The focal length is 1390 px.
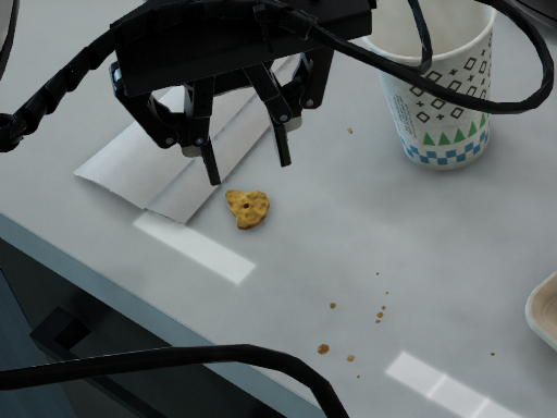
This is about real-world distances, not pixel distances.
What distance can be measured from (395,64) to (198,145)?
198mm

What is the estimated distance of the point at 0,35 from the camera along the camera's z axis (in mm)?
274

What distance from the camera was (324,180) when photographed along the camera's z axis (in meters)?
0.966

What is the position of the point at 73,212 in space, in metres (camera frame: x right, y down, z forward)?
(-0.146, 0.003, 0.992)

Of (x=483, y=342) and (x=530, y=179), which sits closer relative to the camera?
(x=483, y=342)

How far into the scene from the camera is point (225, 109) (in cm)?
101.1

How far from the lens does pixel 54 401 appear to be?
1326mm

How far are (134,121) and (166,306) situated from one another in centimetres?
18.6

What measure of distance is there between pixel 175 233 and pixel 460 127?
0.208 meters

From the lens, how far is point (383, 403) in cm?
83.3

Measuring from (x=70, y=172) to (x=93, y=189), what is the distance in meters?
0.029

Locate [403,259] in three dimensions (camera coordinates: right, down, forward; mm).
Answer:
(81, 33, 905)

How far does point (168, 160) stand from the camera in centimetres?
98.6

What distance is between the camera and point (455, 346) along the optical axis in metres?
0.850

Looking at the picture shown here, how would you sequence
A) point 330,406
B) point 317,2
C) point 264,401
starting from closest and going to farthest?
point 330,406, point 317,2, point 264,401

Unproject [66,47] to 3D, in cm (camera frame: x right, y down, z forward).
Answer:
(-17.0, -13.0, 112.1)

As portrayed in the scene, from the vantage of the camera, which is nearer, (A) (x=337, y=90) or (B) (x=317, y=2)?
(B) (x=317, y=2)

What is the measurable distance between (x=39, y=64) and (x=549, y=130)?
1.354ft

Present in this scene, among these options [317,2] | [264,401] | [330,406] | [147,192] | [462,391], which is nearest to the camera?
[330,406]

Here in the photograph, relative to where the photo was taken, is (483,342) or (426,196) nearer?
(483,342)

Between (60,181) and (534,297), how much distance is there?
373 millimetres

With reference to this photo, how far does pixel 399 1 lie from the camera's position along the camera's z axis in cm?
92.6

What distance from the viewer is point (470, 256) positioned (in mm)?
896
